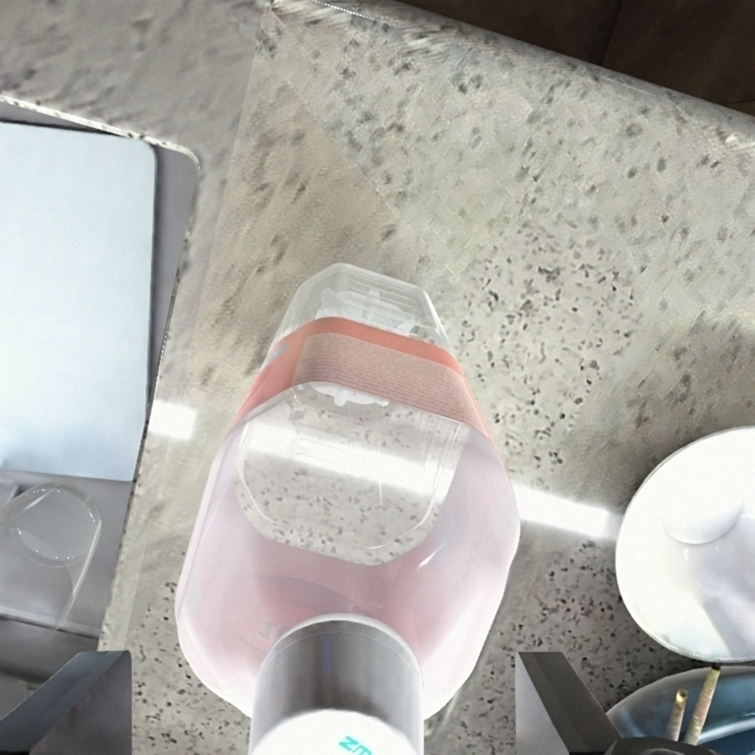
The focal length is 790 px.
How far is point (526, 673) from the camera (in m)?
0.11
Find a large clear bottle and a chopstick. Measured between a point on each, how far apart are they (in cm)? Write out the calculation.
Large clear bottle: pixel (366, 384), depth ≈ 20.0 cm
Chopstick: pixel (708, 686), depth ≈ 33.0 cm
Offset in the image plane ≈ 18.9 cm
Depth offset = 33.0 - 20.0 = 13.0 cm
Straight-line distance = √(offset in the image plane² + depth offset²) = √(18.9² + 13.0²) = 22.9 cm
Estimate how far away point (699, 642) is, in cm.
41.9
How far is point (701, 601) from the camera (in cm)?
43.8
